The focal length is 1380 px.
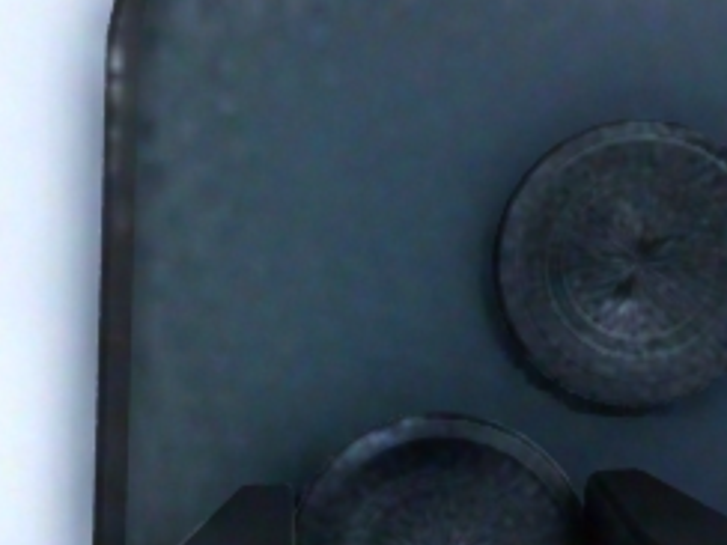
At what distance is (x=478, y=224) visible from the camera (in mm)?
123

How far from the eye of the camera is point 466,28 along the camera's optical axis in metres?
0.123

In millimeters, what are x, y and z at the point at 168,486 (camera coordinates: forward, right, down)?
(121, -17, 19)

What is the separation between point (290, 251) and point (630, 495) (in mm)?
38

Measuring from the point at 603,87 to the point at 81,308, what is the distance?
52 millimetres

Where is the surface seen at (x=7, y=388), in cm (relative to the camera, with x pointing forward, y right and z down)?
(13.0, -3.4, 1.1)

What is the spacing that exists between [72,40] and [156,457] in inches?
1.59

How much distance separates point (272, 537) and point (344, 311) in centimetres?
3.2

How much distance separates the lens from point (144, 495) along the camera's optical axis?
12.1cm

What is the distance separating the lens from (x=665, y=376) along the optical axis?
0.392 ft

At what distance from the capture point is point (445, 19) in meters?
0.123

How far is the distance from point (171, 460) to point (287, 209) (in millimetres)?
24

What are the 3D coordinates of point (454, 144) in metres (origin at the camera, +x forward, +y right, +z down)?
(0.123, 0.008, -0.011)

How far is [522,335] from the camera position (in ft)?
0.393

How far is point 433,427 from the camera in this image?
10.9 centimetres

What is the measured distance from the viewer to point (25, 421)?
0.130 metres

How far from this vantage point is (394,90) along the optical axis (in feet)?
0.401
